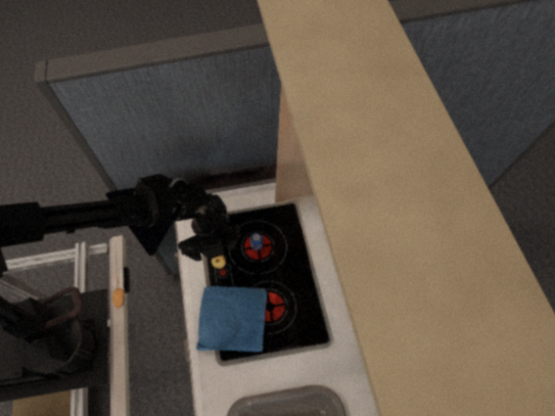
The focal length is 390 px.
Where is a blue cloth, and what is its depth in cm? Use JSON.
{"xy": [220, 317], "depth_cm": 66.1}
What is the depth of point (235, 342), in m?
0.64
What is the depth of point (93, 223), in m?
0.42
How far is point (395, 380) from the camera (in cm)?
21.3
